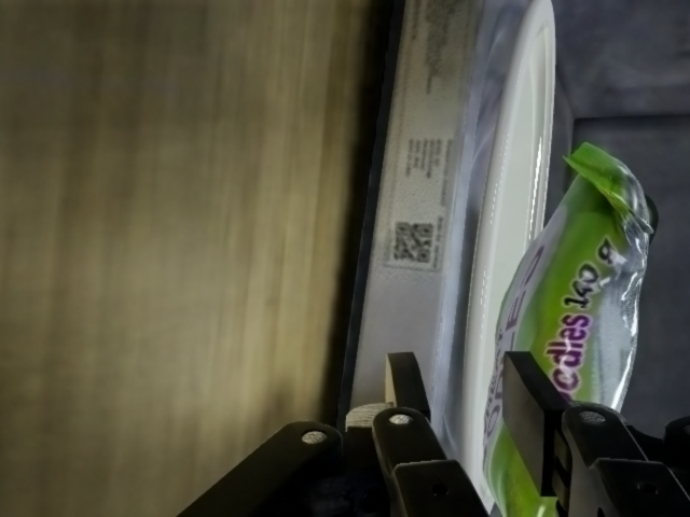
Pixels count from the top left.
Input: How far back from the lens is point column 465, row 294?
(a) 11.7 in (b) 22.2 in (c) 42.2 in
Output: (a)
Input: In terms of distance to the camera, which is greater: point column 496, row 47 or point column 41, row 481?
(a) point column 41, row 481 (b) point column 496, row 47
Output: (b)
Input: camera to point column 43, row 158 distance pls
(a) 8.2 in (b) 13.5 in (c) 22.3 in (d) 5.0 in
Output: (d)
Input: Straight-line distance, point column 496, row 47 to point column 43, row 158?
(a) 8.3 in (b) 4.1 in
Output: (a)
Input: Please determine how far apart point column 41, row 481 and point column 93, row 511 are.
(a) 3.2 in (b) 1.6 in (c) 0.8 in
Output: (c)
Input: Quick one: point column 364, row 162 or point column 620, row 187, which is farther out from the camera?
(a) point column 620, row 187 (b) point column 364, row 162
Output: (b)
